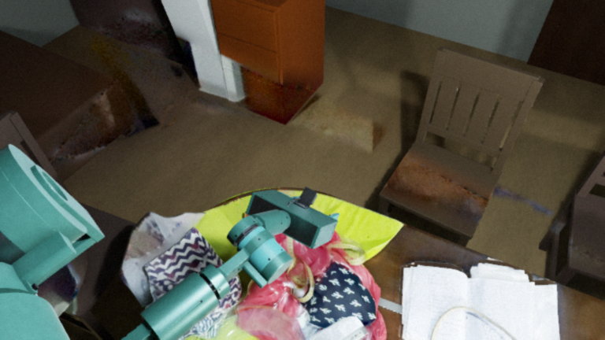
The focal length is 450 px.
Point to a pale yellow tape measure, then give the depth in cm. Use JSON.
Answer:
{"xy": [345, 246], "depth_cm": 140.0}

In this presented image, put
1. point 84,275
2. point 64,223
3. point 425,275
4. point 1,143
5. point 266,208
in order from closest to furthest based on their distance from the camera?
point 64,223 < point 266,208 < point 425,275 < point 1,143 < point 84,275

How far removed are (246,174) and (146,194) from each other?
579mm

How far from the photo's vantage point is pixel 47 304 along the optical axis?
0.25 meters

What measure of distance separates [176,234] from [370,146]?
1594 millimetres

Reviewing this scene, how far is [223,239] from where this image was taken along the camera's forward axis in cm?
145.7

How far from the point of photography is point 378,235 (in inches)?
57.44

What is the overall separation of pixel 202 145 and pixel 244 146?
0.862 feet

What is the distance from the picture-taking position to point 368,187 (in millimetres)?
2572

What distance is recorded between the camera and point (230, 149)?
9.148 ft

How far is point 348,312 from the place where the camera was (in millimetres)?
1244

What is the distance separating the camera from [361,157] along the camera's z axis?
8.956 feet

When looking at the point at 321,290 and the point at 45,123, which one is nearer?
the point at 321,290

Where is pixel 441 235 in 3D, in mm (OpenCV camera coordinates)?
(723, 342, 2351)

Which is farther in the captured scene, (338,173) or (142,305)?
(338,173)

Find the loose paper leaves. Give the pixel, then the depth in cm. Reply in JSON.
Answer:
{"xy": [477, 271], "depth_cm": 135.2}

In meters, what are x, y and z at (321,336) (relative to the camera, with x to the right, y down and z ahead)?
(0.050, 0.452, 1.226)

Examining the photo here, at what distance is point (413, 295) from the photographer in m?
1.31

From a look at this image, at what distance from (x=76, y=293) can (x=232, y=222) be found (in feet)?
2.24
